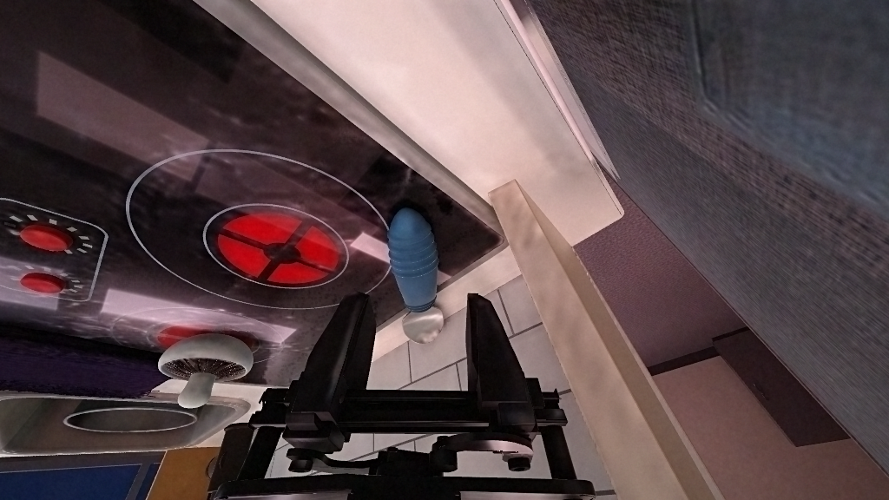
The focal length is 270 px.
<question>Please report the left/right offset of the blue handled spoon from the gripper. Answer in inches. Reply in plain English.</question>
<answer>Roughly 0.2 in to the left for the blue handled spoon.</answer>
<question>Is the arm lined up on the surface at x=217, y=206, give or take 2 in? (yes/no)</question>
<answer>No.</answer>
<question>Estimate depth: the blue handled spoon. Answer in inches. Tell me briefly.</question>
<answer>Depth: 5.0 in.</answer>
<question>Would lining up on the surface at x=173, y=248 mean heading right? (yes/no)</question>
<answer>No.</answer>
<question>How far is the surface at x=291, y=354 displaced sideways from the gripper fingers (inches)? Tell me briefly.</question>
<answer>Estimate: 4.4 in to the left.</answer>
